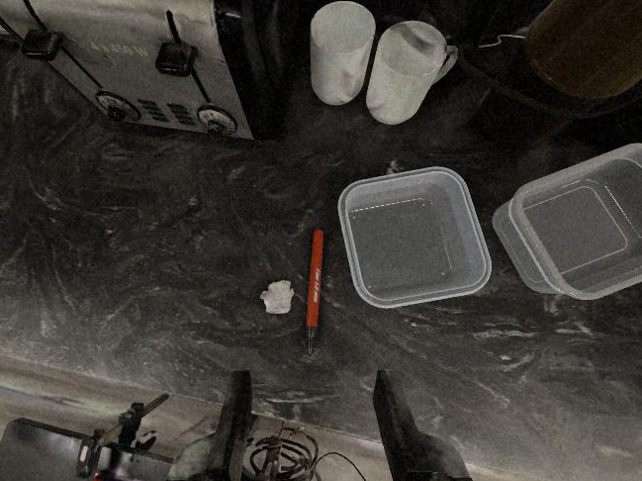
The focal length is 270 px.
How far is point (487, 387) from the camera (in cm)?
31.5
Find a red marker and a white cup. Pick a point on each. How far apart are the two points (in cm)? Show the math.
Red marker: pixel (312, 335), depth ≈ 32.6 cm
White cup: pixel (388, 93), depth ≈ 33.2 cm
Gap in the image plane ≈ 31.3 cm
Depth gap = 33.2 - 32.6 = 0.6 cm
Total distance = sqrt(gap in the image plane^2 + depth gap^2) = sqrt(31.3^2 + 0.6^2) = 31.3 cm
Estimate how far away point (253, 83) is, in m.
0.29
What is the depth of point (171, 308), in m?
0.35
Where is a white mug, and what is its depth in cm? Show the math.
Pixel: (337, 60)
Edges: (310, 52), (369, 52)
Size in the image = 369 - 310 = 59 px
Physical size ≈ 7.3 cm
Depth = focal length * physical size / size in the image = 270 * 7.3 / 59 = 33.4 cm
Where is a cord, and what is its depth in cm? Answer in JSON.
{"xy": [463, 46], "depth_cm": 31.1}
